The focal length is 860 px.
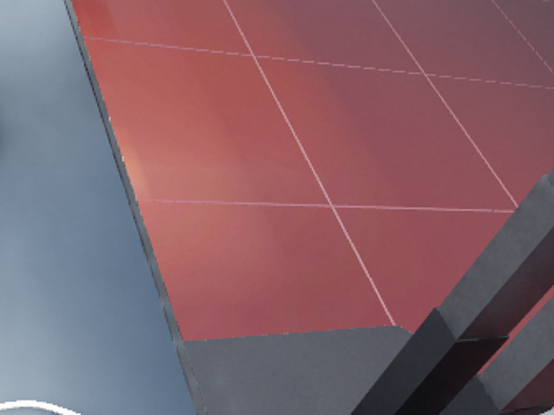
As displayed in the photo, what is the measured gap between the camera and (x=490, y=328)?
38.41 inches

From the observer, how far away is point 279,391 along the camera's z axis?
1280 millimetres

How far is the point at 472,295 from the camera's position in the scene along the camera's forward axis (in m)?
0.948

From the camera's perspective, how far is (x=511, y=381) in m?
0.896

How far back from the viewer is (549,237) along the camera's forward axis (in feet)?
2.863

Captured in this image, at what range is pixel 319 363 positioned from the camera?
1353 millimetres

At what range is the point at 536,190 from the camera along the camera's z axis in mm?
877

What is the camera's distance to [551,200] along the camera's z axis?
86.2 cm
